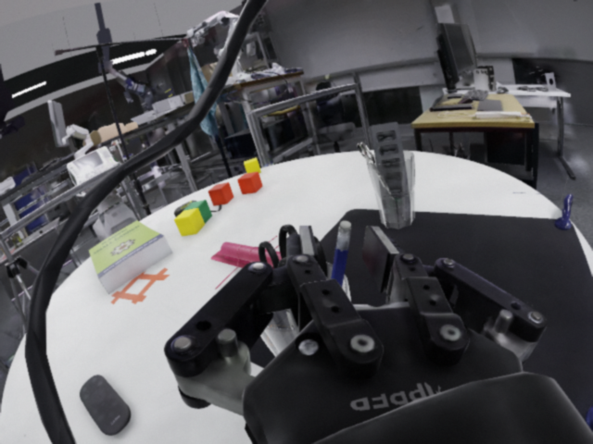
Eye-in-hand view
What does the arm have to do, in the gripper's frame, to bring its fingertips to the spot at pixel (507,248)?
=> right 284 mm, down 90 mm, forward 138 mm
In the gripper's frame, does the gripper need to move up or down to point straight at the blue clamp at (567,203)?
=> down
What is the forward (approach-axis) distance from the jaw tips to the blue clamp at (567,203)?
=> about 142 mm
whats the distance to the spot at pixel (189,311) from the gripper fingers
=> about 336 mm
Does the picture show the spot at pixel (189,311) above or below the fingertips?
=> below
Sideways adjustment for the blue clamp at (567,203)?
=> right 417 mm
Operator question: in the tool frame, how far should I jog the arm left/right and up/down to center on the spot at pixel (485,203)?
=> right 339 mm, down 69 mm
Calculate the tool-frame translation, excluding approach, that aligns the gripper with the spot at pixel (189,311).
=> left 181 mm, down 211 mm
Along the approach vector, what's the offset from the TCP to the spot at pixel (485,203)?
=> about 274 mm
